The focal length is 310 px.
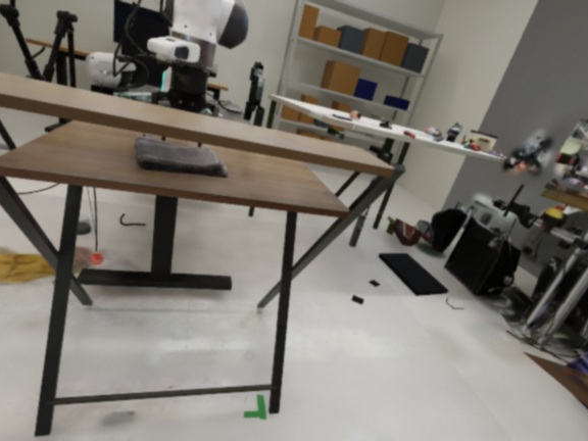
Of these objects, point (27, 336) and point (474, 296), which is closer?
point (27, 336)

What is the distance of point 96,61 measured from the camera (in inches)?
37.79

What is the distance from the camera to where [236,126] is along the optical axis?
543 millimetres

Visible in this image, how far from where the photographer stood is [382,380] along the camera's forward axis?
1.195 m

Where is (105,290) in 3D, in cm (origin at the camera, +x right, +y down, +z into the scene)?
(-76.1, 28.3, 127.0)

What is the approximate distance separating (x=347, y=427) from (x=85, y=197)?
1897 millimetres

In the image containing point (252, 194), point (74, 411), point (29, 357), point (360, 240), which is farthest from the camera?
point (360, 240)

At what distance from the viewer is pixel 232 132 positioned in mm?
488

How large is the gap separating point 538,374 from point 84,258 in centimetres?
213.4

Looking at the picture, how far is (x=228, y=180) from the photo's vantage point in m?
0.672

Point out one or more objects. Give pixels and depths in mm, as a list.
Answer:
- gray cloth (163,161): 622 mm

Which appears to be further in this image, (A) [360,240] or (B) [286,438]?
(A) [360,240]

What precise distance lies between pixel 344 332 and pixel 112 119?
125.0cm

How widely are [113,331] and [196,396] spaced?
0.393m

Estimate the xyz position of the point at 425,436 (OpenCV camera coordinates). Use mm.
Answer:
(428, 704, 1028)

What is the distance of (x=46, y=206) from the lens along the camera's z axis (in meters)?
1.727

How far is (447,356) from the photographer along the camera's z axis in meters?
1.405

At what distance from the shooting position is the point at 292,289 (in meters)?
1.583
